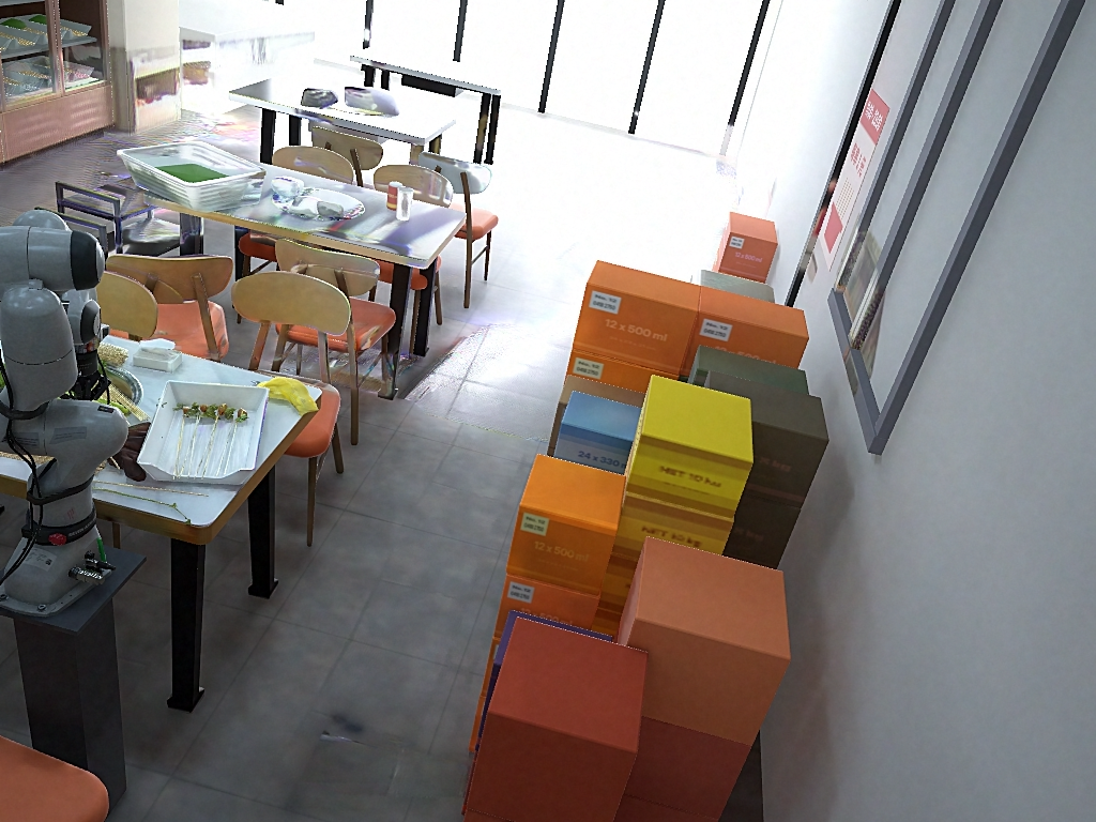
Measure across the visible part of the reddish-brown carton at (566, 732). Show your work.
Physical size ≈ 29.9 cm
Edge pixels: (487, 711), (637, 752)
Size in the image = √((637 − 487)² + (752 − 711)²) = 156 px
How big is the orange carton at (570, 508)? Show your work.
Physical size ≈ 30.9 cm
Edge pixels: (551, 584), (582, 464)
Size in the image = √((582 − 551)² + (584 − 464)²) = 124 px
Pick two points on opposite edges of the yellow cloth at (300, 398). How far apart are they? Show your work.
Physical size ≈ 15.8 cm
Edge pixels: (269, 380), (318, 409)
Size in the image = √((318 − 269)² + (409 − 380)²) = 57 px
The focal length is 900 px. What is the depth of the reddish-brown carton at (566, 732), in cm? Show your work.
Depth = focal length × physical size / size in the image = 900 × 29.9 / 156 = 172.5 cm
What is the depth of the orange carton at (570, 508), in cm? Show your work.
Depth = focal length × physical size / size in the image = 900 × 30.9 / 124 = 224.3 cm
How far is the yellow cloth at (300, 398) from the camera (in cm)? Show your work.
Depth = focal length × physical size / size in the image = 900 × 15.8 / 57 = 249.5 cm
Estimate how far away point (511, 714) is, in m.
1.738
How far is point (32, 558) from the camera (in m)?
1.731
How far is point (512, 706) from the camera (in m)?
1.755
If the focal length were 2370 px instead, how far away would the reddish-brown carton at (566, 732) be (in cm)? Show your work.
Depth = focal length × physical size / size in the image = 2370 × 29.9 / 156 = 454.2 cm
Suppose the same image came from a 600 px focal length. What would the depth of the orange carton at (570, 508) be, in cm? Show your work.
Depth = focal length × physical size / size in the image = 600 × 30.9 / 124 = 149.5 cm
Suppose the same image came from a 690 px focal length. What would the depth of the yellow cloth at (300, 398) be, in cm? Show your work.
Depth = focal length × physical size / size in the image = 690 × 15.8 / 57 = 191.3 cm
